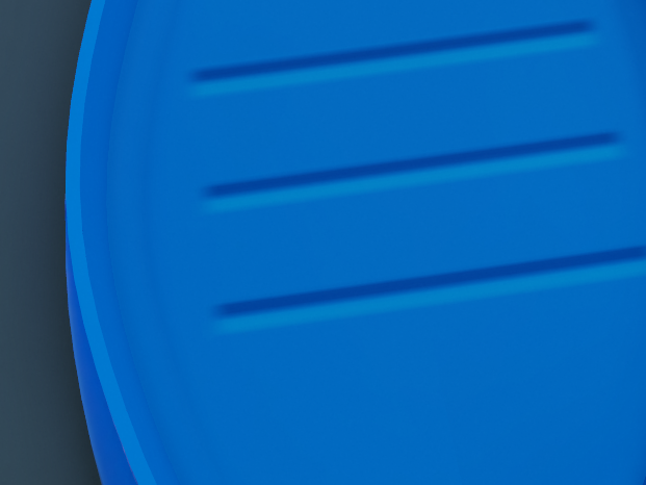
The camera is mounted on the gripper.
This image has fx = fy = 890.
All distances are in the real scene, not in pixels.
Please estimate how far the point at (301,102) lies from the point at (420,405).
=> Looks like 45 mm.
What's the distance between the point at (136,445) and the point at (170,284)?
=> 24 mm
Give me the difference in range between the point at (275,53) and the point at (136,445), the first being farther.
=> I'd say 24 mm.
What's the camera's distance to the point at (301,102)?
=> Somewhere near 124 mm.
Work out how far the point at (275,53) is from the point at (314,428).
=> Roughly 53 mm in a straight line.
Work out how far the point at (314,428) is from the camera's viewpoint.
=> 109 mm or so.
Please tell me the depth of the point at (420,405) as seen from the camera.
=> Its depth is about 110 mm.
